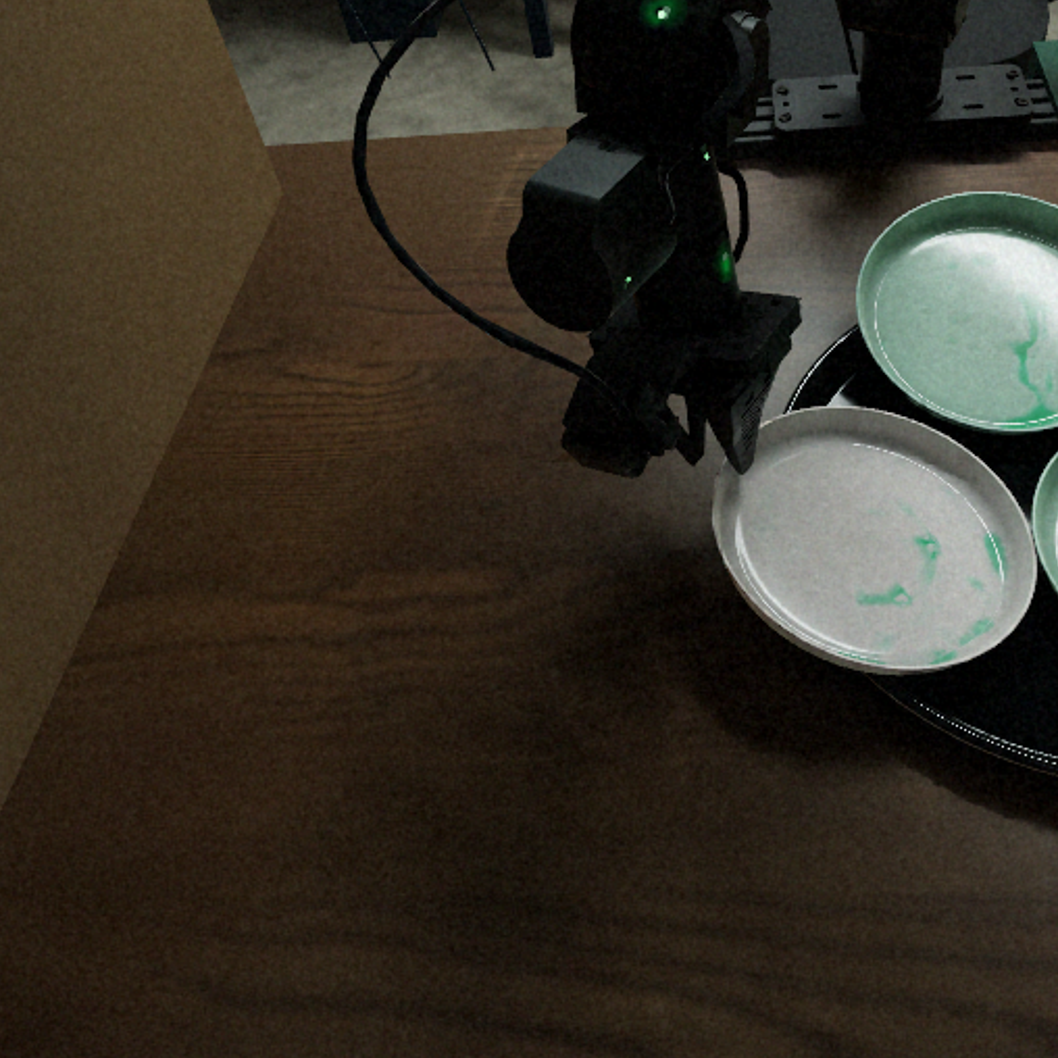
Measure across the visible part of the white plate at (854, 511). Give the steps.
Real span ≈ 18.6 cm
Edge pixels: (720, 465), (1022, 616)
Span in the image = √((1022 − 720)² + (616 − 465)²) = 338 px
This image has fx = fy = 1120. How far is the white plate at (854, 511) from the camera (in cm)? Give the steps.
Depth = focal length × real span / span in the image = 1120 × 18.6 / 338 = 61.6 cm
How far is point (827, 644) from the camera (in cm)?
59.9
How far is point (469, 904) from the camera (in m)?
0.562
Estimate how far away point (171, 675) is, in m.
0.666
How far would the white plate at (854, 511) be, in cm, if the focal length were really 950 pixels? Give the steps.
Depth = focal length × real span / span in the image = 950 × 18.6 / 338 = 52.3 cm
